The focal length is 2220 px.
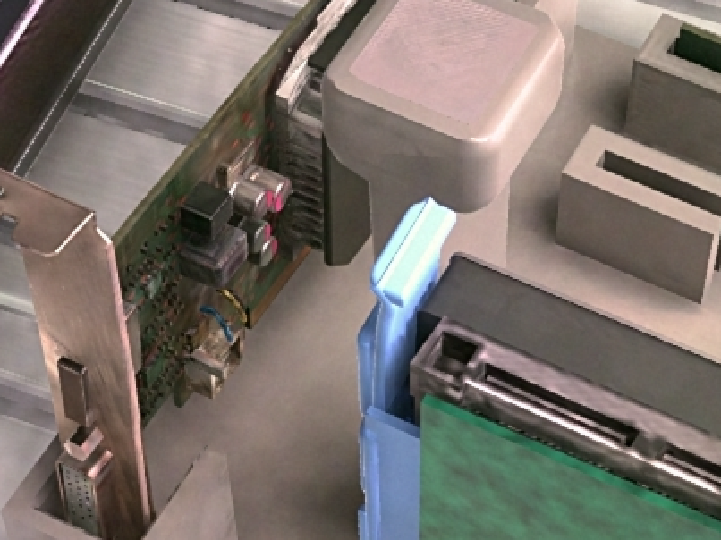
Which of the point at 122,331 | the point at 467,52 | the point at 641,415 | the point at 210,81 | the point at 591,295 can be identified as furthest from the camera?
the point at 210,81

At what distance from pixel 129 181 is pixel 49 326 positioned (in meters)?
0.138

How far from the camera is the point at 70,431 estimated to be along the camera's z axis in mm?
390

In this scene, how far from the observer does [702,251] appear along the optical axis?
456 millimetres

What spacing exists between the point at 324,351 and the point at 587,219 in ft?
0.204

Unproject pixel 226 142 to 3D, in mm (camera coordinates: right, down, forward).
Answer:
(-24, -23, 403)

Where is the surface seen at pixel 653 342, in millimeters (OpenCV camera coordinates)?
(38, 9, 284)

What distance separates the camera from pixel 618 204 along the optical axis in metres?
0.459

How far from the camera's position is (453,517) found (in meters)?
0.303

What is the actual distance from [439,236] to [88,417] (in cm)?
11.8

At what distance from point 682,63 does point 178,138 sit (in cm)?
12.3

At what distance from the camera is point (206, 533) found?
0.411 m

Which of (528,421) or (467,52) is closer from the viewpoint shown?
(528,421)

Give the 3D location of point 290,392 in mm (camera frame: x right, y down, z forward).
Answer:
(-14, 25, 459)

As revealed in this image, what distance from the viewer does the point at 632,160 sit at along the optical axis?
0.462 metres

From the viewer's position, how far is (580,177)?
0.460 metres

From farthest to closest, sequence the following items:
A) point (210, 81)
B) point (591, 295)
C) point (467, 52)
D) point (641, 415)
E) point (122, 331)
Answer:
point (210, 81)
point (591, 295)
point (122, 331)
point (467, 52)
point (641, 415)

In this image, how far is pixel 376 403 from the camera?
0.296m

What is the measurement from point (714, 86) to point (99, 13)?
0.140 meters

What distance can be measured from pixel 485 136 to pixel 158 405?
0.420ft

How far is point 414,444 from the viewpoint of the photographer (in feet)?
0.965

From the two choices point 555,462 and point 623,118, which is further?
point 623,118

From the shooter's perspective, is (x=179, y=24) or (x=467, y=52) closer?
(x=467, y=52)
